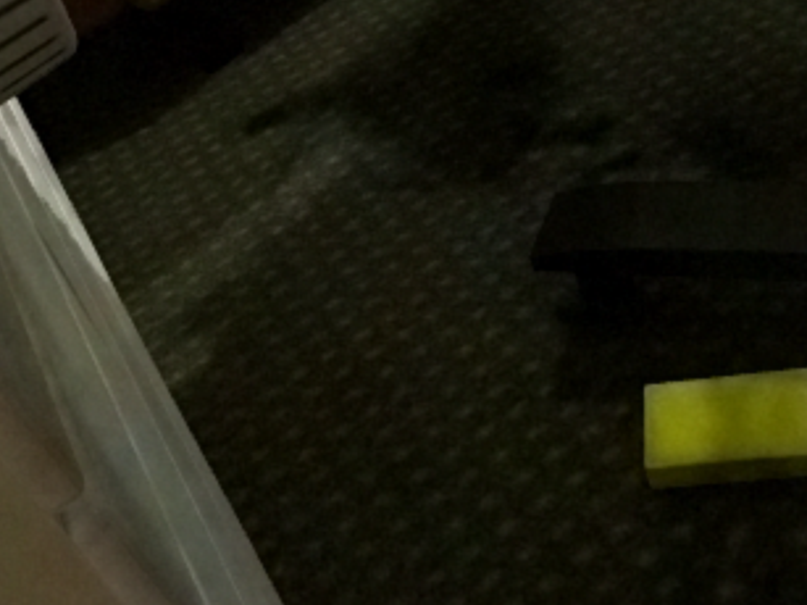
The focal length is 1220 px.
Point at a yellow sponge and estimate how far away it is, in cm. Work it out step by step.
Location: (747, 432)
Edge pixels: (732, 376), (743, 480)
Size in the image = sqrt((743 - 732)**2 + (480 - 376)**2) = 105 px
Physical size ~ 6.9 cm
Distance = focal length * physical size / size in the image = 1220 * 6.9 / 105 = 80.2 cm
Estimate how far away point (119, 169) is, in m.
1.248
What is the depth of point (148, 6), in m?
1.227
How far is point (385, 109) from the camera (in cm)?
118.9
